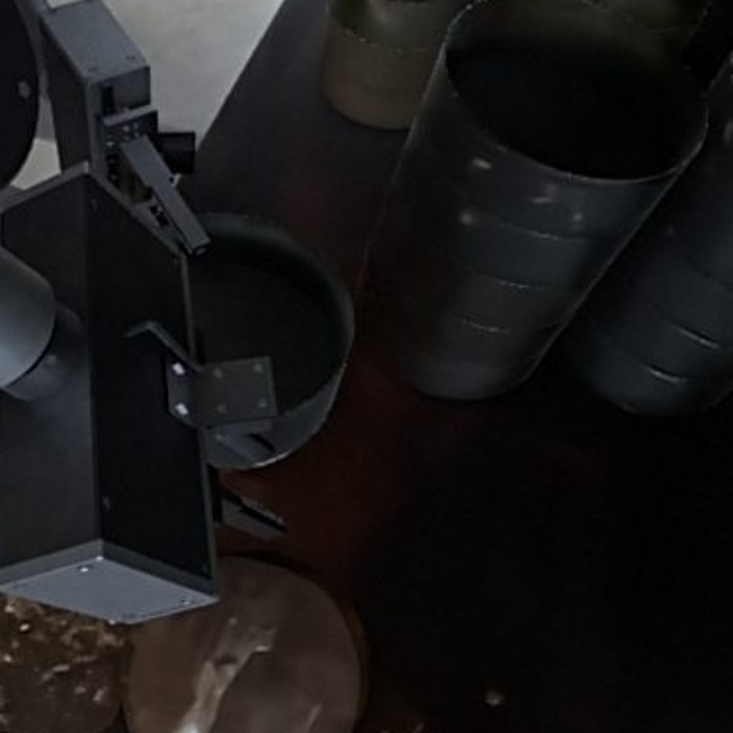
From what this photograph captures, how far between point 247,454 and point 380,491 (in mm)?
213

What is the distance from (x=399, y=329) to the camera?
667 millimetres

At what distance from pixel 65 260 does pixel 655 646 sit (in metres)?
0.49

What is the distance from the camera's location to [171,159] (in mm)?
607

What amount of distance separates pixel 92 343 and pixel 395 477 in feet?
1.29

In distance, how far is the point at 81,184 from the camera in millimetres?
336

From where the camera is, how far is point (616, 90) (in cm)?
62.7

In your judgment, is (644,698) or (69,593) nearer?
(69,593)

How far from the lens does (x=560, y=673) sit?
2.011 feet

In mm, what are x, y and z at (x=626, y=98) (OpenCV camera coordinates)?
(171, -180, 625)

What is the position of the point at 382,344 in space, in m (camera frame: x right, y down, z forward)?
(0.010, -0.017, 0.696)

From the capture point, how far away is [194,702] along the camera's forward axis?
545 mm

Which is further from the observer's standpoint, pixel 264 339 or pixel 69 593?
pixel 264 339

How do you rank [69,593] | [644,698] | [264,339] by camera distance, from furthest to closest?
1. [644,698]
2. [264,339]
3. [69,593]

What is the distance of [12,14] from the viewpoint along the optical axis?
178 millimetres

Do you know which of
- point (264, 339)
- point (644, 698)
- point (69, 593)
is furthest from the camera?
point (644, 698)

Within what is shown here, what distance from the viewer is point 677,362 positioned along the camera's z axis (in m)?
0.68

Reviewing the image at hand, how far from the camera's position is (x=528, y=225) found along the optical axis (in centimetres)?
54.1

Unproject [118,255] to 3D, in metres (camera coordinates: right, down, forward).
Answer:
(-0.097, -0.044, 0.341)

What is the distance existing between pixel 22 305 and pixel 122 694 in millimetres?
356

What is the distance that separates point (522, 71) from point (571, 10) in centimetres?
4.6

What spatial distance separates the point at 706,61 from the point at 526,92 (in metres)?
0.42
